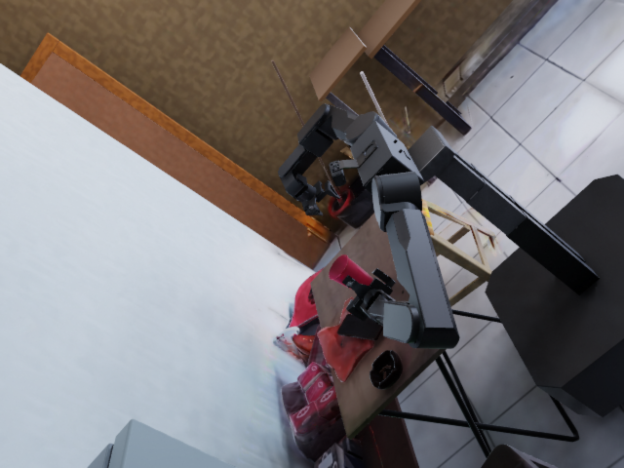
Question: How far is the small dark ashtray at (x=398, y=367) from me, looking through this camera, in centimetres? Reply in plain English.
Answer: Close to 164 centimetres.

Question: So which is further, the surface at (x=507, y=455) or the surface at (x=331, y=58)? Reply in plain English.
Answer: The surface at (x=331, y=58), by depth.

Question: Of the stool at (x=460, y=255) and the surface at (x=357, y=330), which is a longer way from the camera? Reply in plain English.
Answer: The stool at (x=460, y=255), by depth.

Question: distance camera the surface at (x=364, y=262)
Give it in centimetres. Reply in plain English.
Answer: Depth: 214 centimetres.

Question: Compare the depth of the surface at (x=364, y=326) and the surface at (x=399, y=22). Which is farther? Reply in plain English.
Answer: The surface at (x=399, y=22) is the more distant one.

